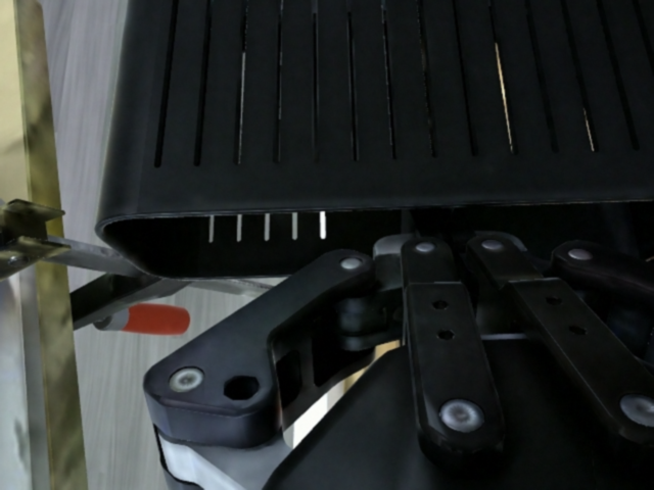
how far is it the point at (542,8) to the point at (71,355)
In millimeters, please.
259 millimetres
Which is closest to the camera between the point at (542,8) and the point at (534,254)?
The point at (542,8)
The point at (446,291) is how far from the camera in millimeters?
101 millimetres
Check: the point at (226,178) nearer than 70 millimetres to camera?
No
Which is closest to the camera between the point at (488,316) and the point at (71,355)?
The point at (488,316)
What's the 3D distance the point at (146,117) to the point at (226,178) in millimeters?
28 millimetres
